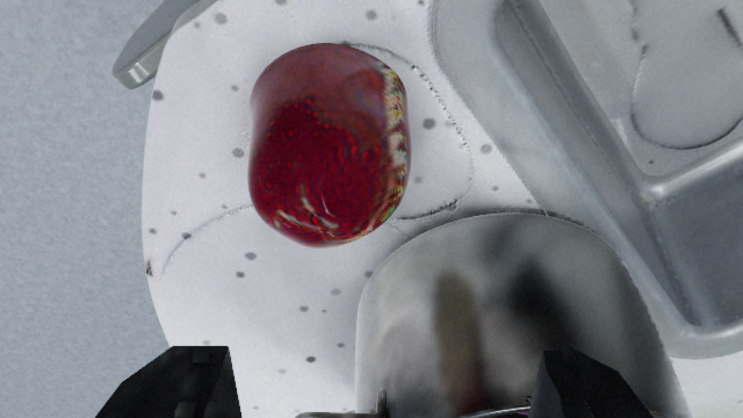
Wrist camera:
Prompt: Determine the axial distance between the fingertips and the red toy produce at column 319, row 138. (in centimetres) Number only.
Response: 5.0

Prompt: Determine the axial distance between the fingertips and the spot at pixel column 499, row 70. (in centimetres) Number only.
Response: 7.9

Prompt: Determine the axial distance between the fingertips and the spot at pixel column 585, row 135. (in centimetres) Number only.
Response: 14.2

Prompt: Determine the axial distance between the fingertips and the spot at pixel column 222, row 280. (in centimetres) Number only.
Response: 8.5

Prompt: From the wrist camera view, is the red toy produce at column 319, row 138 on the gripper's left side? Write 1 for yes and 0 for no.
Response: 1

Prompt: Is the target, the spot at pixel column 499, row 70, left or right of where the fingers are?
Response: right

